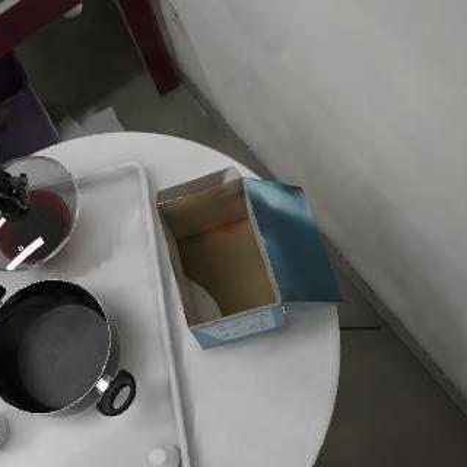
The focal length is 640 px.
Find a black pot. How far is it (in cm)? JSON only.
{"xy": [53, 330], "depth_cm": 125.8}
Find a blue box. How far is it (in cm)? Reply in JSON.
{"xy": [248, 302], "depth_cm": 118.8}
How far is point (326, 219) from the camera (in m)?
1.770
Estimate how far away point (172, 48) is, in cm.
216.9
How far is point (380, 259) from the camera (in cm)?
155.9
